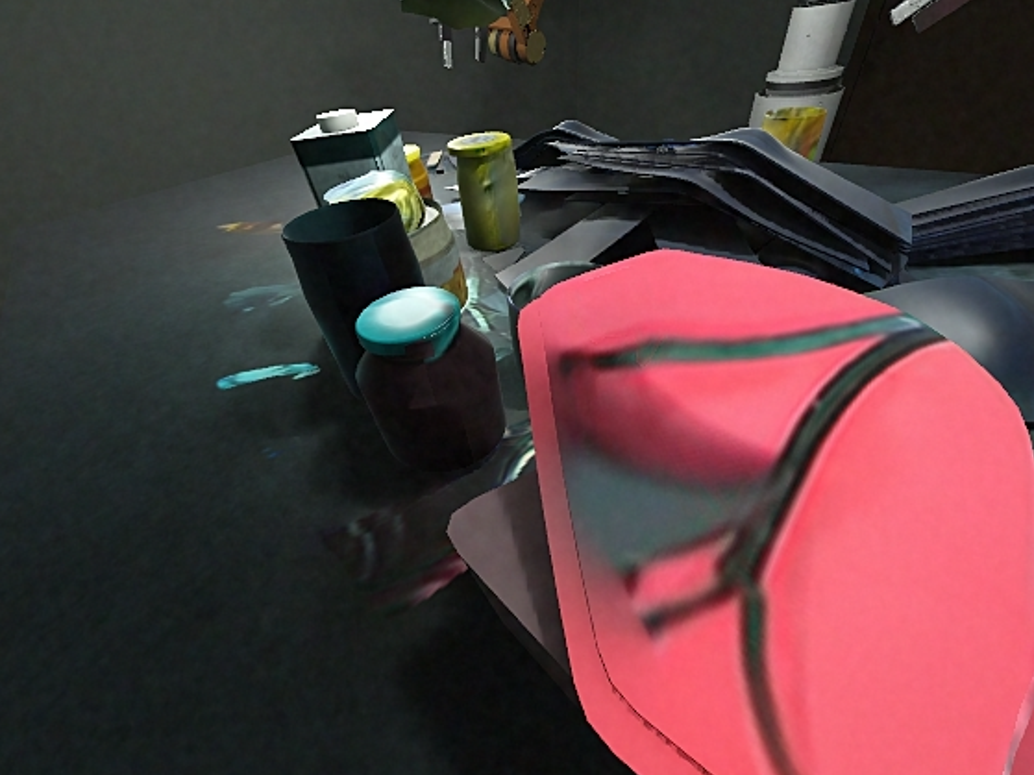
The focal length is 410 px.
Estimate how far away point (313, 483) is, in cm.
27.2
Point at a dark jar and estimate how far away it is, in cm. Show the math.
Location: (426, 400)
Endpoints: (377, 423), (499, 377)
Span in pixels = √((499 − 377)² + (423 − 377)²) = 130 px
Physical span ≈ 7.7 cm
Depth = focal length × physical span ÷ span in pixels = 410 × 7.7 ÷ 130 = 24.3 cm
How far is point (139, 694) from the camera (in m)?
0.191
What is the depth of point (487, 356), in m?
0.243
